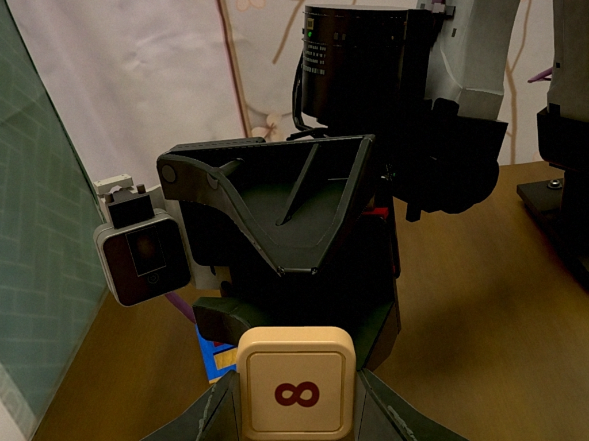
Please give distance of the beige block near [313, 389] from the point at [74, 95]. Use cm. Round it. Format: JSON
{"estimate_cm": 63}

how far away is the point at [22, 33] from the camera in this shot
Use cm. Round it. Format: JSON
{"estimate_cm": 57}

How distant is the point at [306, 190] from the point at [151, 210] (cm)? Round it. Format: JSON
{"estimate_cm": 11}

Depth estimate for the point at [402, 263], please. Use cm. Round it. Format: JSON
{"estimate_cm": 58}

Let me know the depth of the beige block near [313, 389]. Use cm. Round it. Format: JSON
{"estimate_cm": 13}

